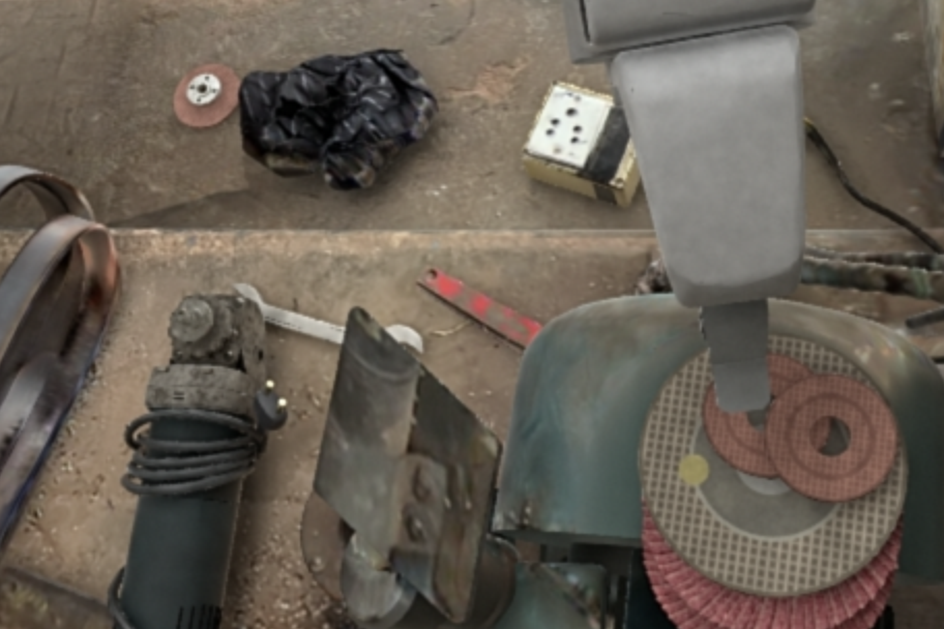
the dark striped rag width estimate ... 6.3 in
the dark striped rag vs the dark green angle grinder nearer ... the dark green angle grinder
